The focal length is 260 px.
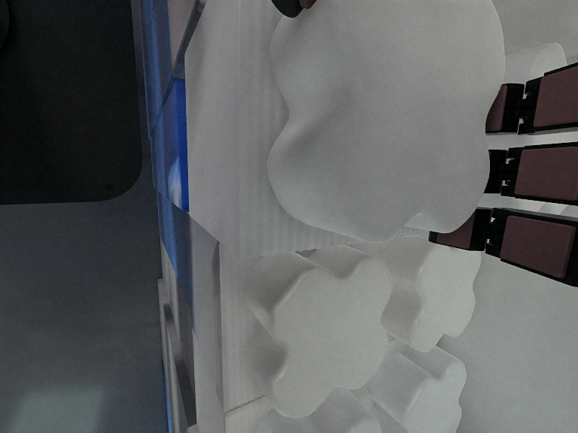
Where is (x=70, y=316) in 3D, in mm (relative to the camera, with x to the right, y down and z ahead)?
(-645, 297, 781)

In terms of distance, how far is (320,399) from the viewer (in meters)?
0.20

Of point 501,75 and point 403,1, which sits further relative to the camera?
point 501,75

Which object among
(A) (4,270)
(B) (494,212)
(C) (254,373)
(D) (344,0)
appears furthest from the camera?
(A) (4,270)

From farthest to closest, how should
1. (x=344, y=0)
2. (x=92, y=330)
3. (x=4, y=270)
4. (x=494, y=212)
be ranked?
(x=92, y=330), (x=4, y=270), (x=494, y=212), (x=344, y=0)

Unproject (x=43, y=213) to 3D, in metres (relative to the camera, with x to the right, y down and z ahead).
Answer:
(-0.668, -0.007, 0.719)

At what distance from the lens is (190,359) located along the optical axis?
0.42m

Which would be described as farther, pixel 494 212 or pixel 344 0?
pixel 494 212

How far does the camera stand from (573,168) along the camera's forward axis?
0.12m

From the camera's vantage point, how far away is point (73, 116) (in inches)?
16.45

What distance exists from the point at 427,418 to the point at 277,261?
265mm

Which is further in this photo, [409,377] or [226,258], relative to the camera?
[409,377]

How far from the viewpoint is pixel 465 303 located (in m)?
0.30

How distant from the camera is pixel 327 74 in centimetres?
10.4

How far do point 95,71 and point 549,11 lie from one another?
0.55 metres

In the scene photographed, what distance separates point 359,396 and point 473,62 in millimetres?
334

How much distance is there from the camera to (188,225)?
0.31 metres

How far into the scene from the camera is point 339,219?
105 mm

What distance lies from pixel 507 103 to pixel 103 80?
533 mm

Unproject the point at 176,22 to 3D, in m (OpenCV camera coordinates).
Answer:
(-0.104, -0.179, 0.244)

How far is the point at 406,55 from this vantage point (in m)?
0.10

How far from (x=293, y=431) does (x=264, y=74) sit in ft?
0.87

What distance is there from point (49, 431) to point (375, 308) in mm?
1131
